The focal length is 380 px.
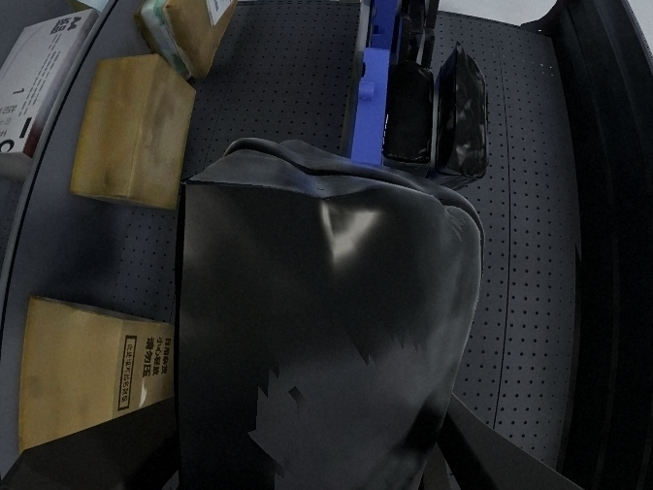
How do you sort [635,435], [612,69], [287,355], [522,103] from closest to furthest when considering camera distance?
[287,355], [635,435], [612,69], [522,103]

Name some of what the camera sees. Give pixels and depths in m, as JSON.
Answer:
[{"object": "brown box", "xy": [148, 89], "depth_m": 0.495}, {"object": "black parcel", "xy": [341, 308], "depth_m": 0.042}]

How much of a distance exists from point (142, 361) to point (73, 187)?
29.0 cm

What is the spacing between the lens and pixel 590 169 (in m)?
0.609

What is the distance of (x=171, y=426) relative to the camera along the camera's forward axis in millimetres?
62

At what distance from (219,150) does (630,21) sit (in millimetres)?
835

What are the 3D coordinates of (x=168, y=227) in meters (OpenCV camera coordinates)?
(-0.310, -0.034, 0.701)

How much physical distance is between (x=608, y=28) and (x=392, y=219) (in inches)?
32.22

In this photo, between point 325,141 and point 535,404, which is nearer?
point 535,404

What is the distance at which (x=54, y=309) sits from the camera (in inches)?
16.56

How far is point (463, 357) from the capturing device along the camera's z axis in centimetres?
60.4

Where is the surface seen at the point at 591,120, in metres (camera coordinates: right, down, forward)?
(0.513, -0.242, 0.587)

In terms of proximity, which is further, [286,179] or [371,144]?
[371,144]

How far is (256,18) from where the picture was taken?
819 mm

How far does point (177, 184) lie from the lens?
0.638 m

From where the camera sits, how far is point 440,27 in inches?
30.46

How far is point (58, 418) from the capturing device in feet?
1.255

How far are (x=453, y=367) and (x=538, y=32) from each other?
1.028 m
